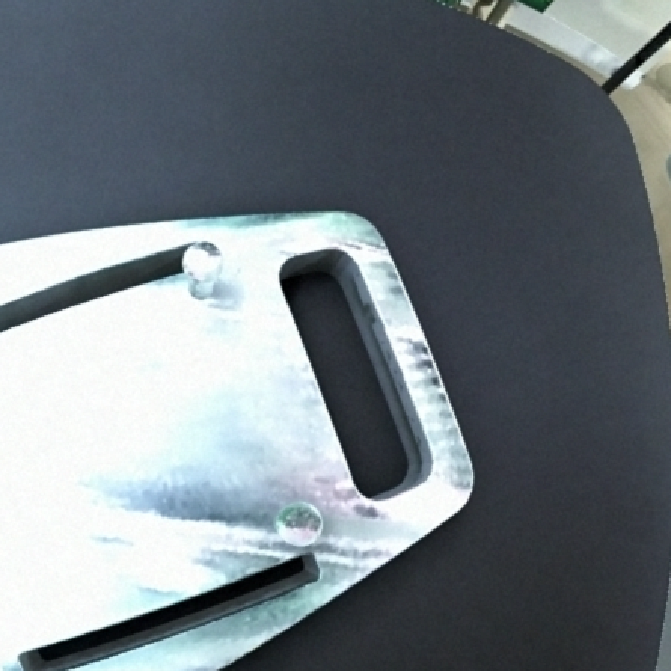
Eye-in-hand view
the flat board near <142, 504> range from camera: 5 inches.
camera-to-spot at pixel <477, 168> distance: 10 inches.
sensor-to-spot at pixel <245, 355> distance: 6 inches.
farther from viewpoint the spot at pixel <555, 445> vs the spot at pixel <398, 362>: The spot at pixel <555, 445>.
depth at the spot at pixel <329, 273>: 8 inches.
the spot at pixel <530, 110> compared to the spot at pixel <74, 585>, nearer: The spot at pixel <74, 585>.
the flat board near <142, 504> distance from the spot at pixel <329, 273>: 4 inches.
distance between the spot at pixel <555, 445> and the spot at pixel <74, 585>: 8 inches.
